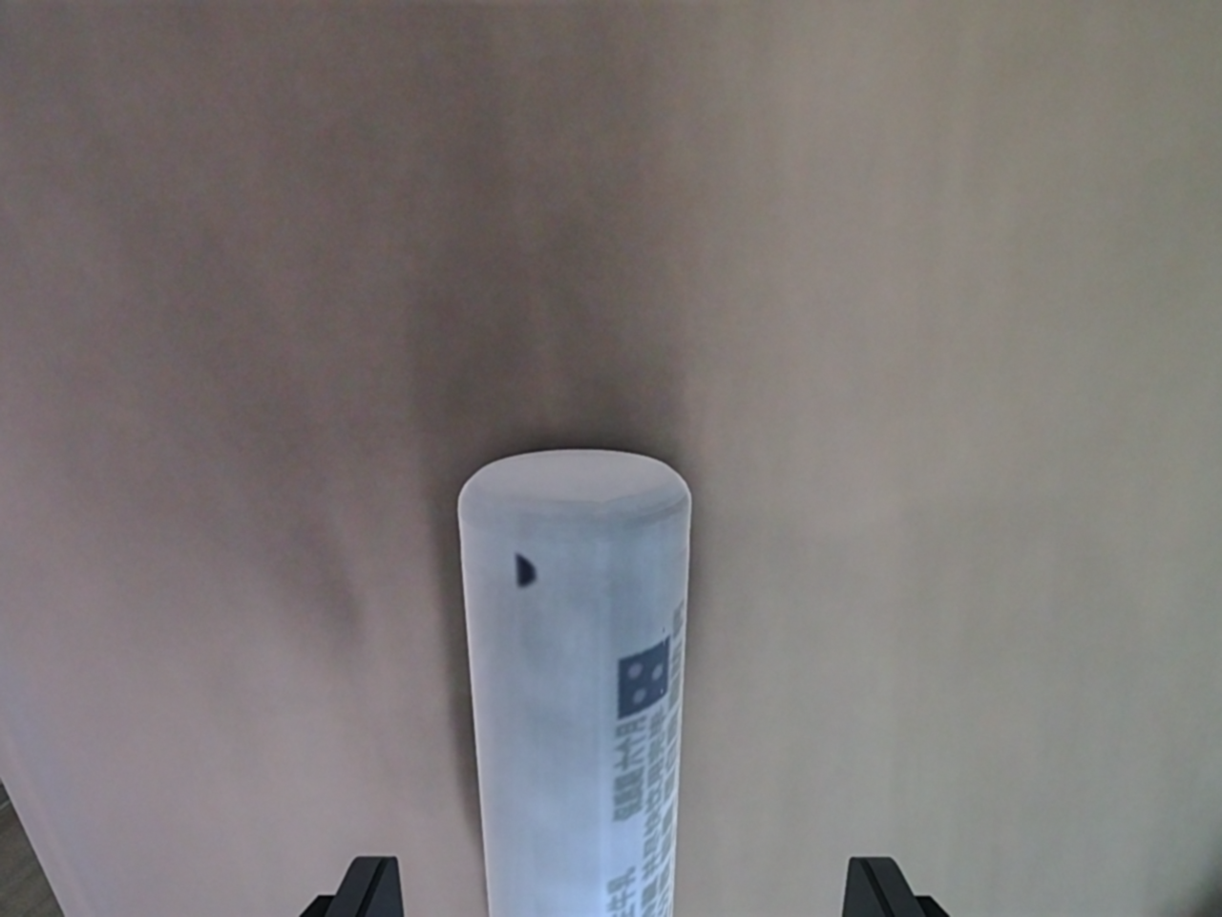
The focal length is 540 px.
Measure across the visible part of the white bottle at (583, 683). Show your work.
Actual size ≈ 4.5 cm
Edges: (471, 683), (682, 683)
Apparent size = 682 - 471 = 211 px
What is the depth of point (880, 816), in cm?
17.4
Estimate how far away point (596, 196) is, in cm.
12.8
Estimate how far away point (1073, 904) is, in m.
0.186
